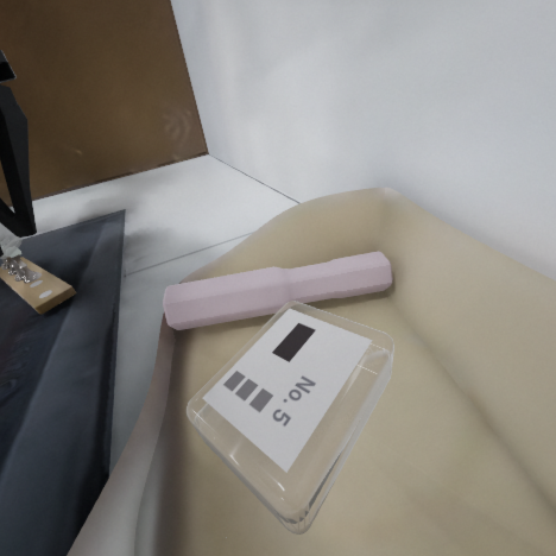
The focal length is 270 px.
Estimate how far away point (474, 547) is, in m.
0.06
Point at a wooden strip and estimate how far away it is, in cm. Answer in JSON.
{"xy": [33, 294], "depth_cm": 18.2}
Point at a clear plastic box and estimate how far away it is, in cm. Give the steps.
Position in the image: (304, 358)
Edge pixels: (237, 476), (382, 331)
Size in the image = sqrt((382 - 237)**2 + (476 - 331)**2) = 205 px
Physical size ~ 5.5 cm
Distance from the camera = focal length * physical size / size in the image = 270 * 5.5 / 205 = 7.2 cm
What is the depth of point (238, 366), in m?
0.08
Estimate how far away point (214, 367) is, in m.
0.11
